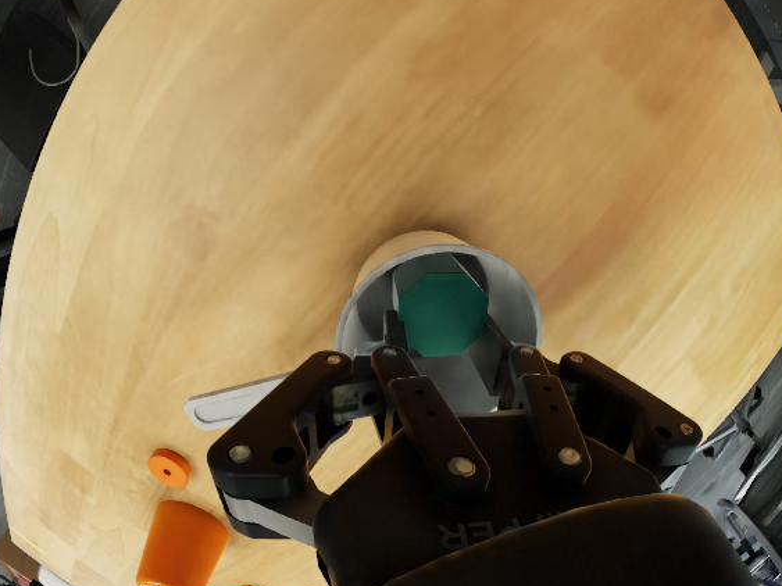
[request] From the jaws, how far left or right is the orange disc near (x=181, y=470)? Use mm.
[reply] 175 mm left, approximately.
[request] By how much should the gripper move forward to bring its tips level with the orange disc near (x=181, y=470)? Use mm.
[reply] About 27 mm.
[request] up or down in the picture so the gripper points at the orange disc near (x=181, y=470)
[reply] Nudge it down.
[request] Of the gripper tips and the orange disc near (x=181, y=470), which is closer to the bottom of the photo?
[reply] The orange disc near (x=181, y=470) is nearer the bottom of the photo than the gripper tips.
